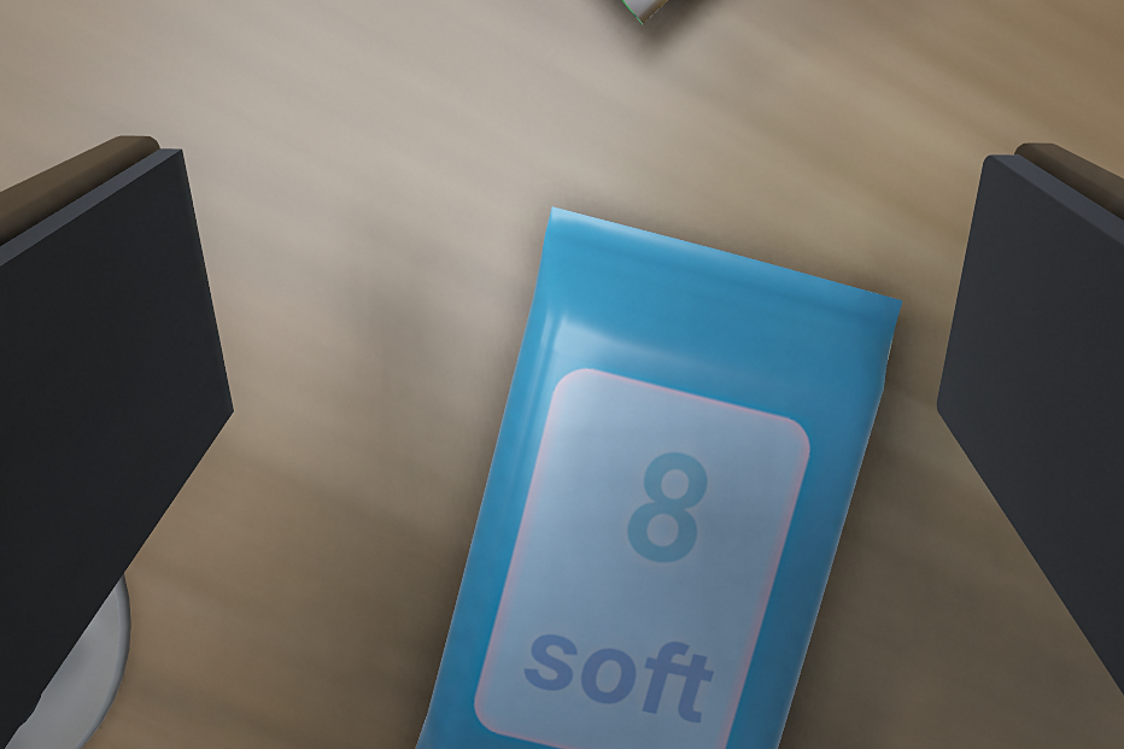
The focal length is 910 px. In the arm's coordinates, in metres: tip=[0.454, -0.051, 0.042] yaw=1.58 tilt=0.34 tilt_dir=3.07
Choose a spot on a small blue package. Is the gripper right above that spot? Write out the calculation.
Small blue package: at (624, 433)
Where the gripper would land: (584, 267)
Offset right in the image ≈ 0.006 m
Offset up in the image ≈ -0.024 m
Image right, in the arm's axes = (cos(yaw), sin(yaw)) = (cos(1.58), sin(1.58)) = (-0.009, 1.000)
Image up, in the arm's axes = (-sin(yaw), cos(yaw)) = (-1.000, -0.009)
Move = offset right · image right + offset up · image up = 0.006 · (-0.009, 1.000) + (-0.024) · (-1.000, -0.009) = (0.024, 0.006) m
Goal = tip + move = (0.454, -0.051) + (0.024, 0.006) = (0.478, -0.045) m
Length of the move = √(0.024² + 0.006²) = 0.025 m
Lined up (within 0.02 m)? 0.025 ≥ 0.02, so no
